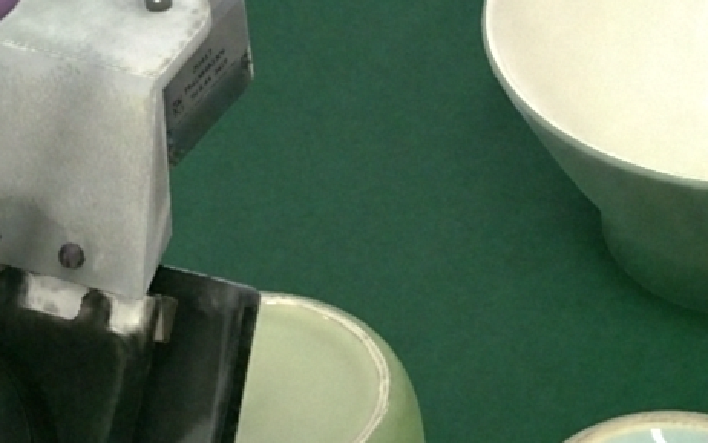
Q1. Which sits closer to the camera, point column 121, row 135 or point column 373, row 233, in this frame?
A1. point column 121, row 135

Q2. Can you tell how far point column 413, row 324 is from the camera in cm? Round it.
A2. Depth: 92 cm.

Q3. Roughly how far is point column 359, row 5 from point column 498, row 318 in the actual scene in cm? Round it.
A3. About 16 cm apart.

Q4. I'm wondering how far point column 373, row 233 is from point column 515, row 284. Measure in cm. Round it.
A4. Estimated: 5 cm.

Q5. what's the real distance point column 439, row 103 to point column 413, row 324
Measure in cm. Round it.
A5. 10 cm

Q6. Where along the depth axis is point column 439, row 103, counting from the camera in cm? Round it.
A6. Depth: 100 cm.

Q7. Estimate depth: point column 359, row 5. Measure in cm. Round it.
A7. It's about 104 cm away.

